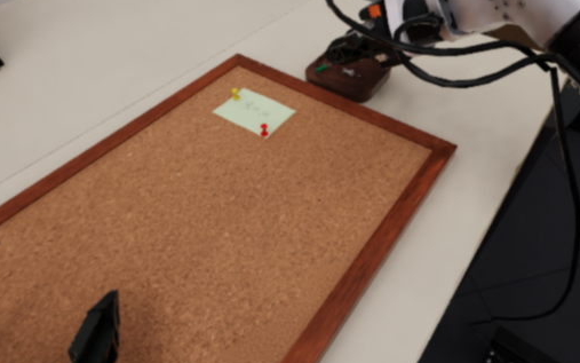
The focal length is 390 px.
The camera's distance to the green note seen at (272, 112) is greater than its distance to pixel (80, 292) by 0.113 m.
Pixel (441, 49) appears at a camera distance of 0.232 m.
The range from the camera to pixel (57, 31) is 0.595 m.
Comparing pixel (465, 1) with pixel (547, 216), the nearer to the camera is pixel (465, 1).
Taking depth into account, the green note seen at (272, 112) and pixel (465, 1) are 0.218 m apart.
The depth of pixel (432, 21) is 0.275 m.
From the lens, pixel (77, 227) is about 0.343 m away.
